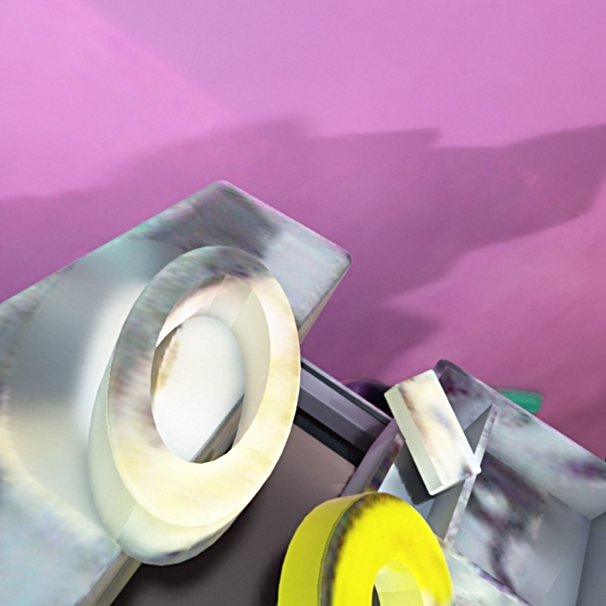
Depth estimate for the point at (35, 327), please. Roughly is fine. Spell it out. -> nineteen centimetres
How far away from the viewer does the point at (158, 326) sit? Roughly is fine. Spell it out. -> eighteen centimetres
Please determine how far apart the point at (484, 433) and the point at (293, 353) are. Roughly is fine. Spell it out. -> twelve centimetres
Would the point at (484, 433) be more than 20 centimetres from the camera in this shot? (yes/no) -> yes
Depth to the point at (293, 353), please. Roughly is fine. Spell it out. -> nineteen centimetres
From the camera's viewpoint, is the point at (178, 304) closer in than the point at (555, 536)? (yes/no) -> yes
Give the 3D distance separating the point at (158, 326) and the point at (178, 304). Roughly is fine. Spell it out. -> two centimetres
